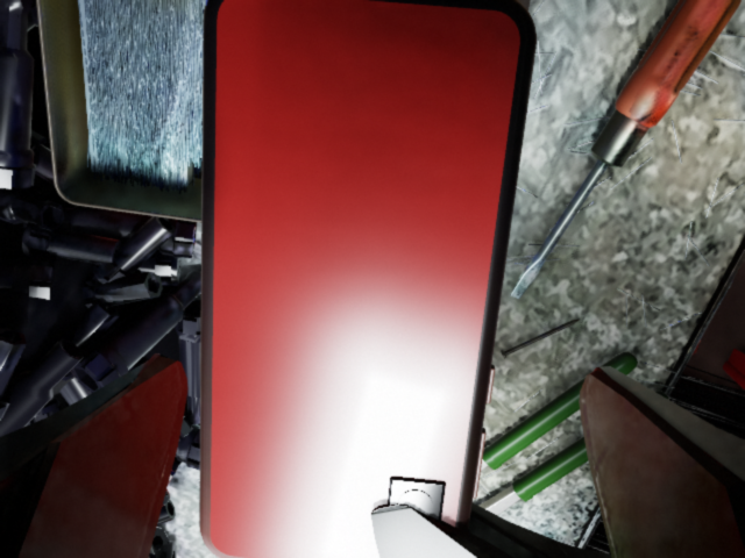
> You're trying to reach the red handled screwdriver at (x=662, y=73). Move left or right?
Right.
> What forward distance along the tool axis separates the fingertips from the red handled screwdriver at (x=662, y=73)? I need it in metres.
0.163 m.
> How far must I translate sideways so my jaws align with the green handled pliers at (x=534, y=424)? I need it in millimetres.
Right 84 mm.
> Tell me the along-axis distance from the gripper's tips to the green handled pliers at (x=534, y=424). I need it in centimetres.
10.3 cm.
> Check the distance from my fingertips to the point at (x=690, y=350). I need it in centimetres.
27.1 cm.
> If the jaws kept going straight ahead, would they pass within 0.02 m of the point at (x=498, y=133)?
No.
